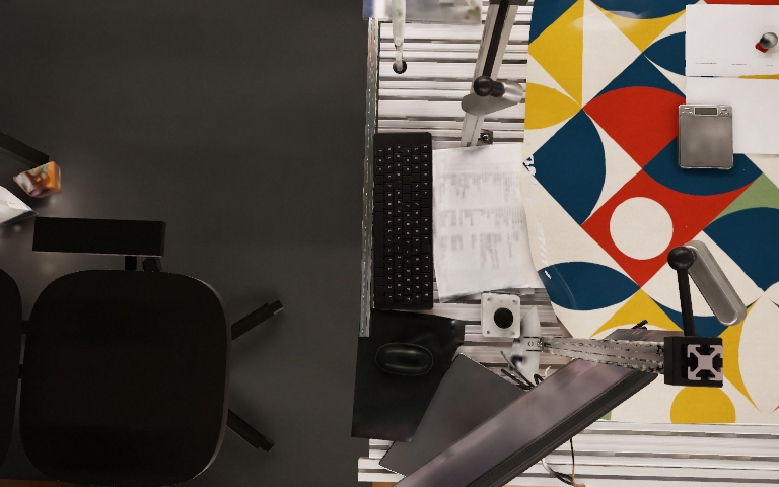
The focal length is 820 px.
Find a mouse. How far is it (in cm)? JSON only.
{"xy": [410, 359], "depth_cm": 152.6}
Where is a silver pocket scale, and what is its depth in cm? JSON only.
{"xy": [700, 152], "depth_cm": 158.7}
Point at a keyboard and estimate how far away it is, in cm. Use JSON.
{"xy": [402, 283], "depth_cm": 156.6}
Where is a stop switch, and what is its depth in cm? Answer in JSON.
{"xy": [504, 315], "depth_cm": 148.5}
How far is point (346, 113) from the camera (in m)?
2.389
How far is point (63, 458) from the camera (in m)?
1.822
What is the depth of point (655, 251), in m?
1.584
